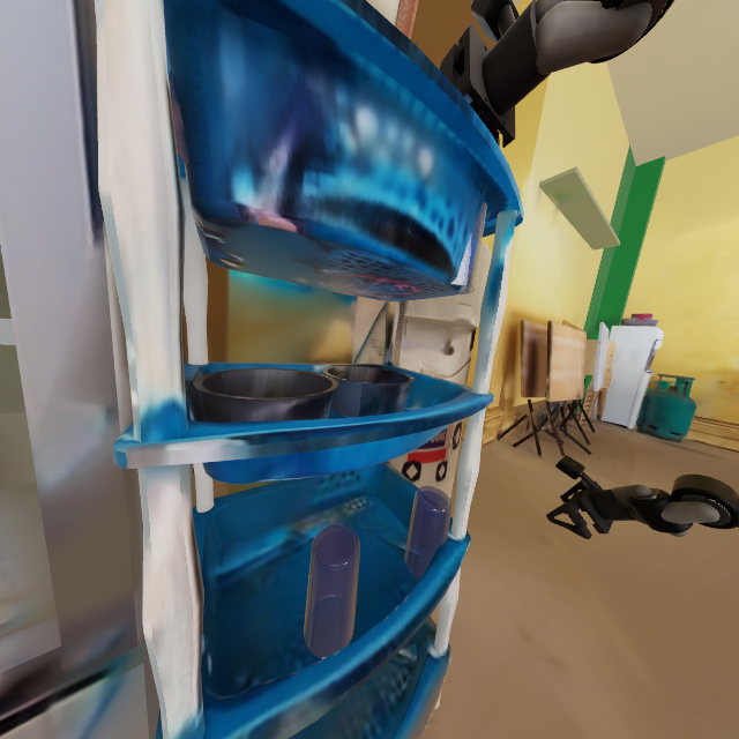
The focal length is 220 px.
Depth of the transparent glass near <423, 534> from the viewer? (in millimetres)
368 mm.
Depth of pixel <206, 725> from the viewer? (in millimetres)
184 mm.
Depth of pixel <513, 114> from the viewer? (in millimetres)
280 mm.
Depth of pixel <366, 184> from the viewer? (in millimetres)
180 mm.
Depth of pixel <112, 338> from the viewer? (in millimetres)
223 mm.
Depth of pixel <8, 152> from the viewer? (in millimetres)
173 mm.
